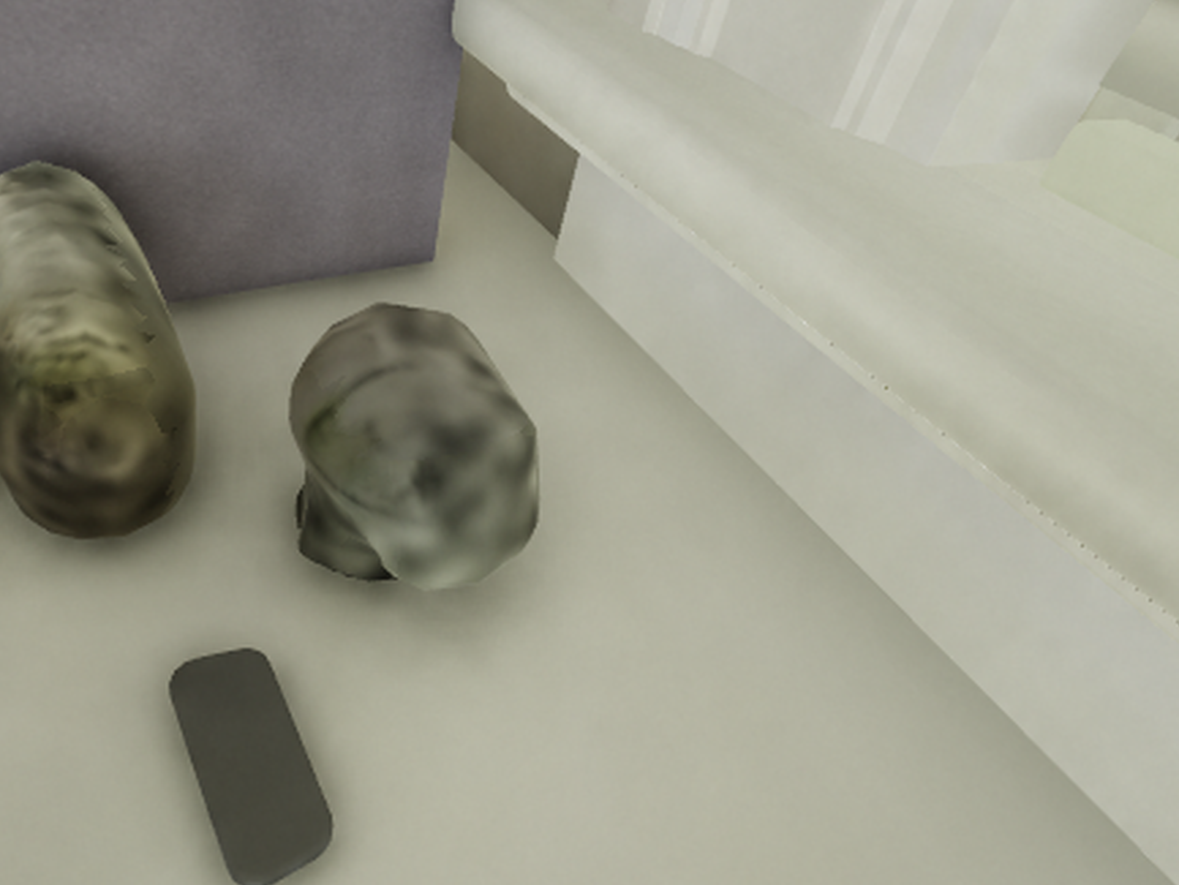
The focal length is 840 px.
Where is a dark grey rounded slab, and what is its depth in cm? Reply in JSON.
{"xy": [273, 837], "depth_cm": 13.2}
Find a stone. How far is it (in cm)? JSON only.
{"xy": [53, 415], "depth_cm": 15.3}
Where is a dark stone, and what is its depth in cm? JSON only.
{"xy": [388, 507], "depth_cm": 14.6}
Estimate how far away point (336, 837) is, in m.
0.137
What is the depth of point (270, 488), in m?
0.193
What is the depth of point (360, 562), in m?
0.173
